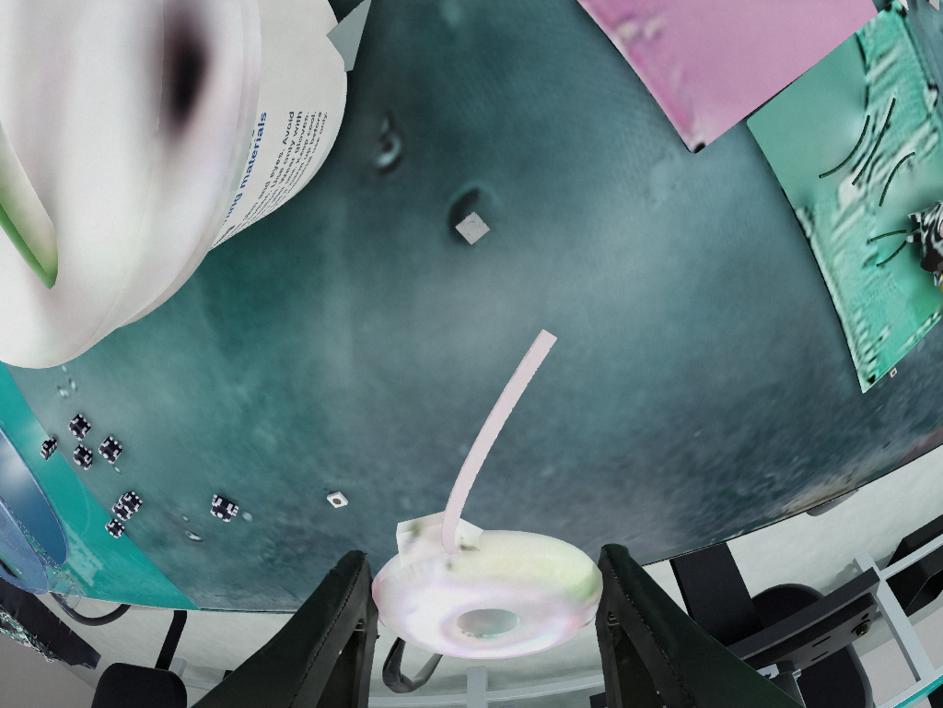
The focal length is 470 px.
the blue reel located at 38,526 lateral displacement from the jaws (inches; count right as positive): -10.2
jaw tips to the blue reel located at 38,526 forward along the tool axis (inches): 2.0
